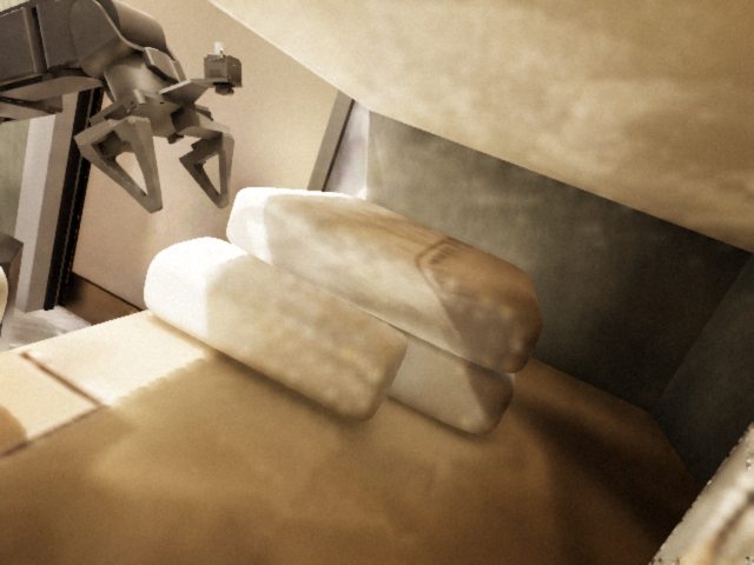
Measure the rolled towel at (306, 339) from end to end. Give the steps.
Actual span ≈ 21.6 cm
Opposite edges: (152, 261), (392, 383)
Span in the image = sqrt((392 - 152)^2 + (383 - 261)^2) = 269 px
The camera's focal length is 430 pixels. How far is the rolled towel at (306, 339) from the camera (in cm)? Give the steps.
Depth = focal length * actual span / span in the image = 430 * 21.6 / 269 = 34.5 cm
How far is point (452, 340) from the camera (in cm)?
38.0
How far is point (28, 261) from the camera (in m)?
0.922
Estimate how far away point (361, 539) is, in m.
0.240
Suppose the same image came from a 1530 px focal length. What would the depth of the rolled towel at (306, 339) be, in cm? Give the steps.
Depth = focal length * actual span / span in the image = 1530 * 21.6 / 269 = 122.9 cm
